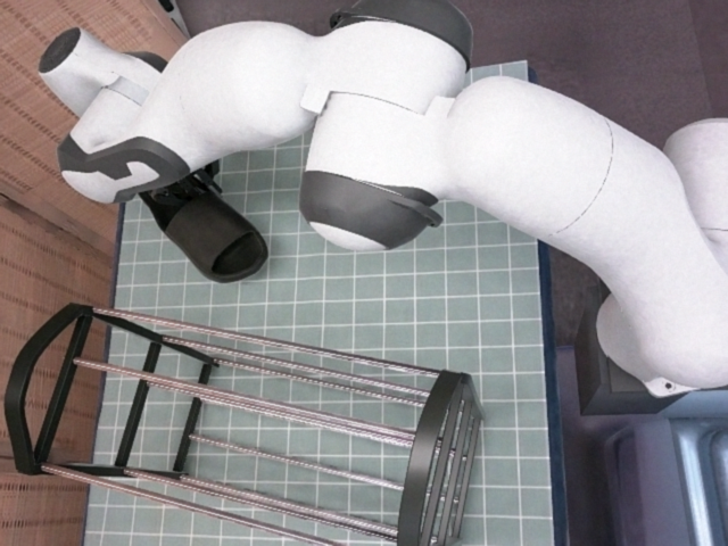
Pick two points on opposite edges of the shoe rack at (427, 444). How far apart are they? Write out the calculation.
True span: about 50.3 cm
Edges: (5, 388), (470, 473)
Span in pixels = sqrt((470 - 5)^2 + (473 - 388)^2) = 473 px
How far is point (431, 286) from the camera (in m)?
1.087
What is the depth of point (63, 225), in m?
1.371
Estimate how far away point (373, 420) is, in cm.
104.7
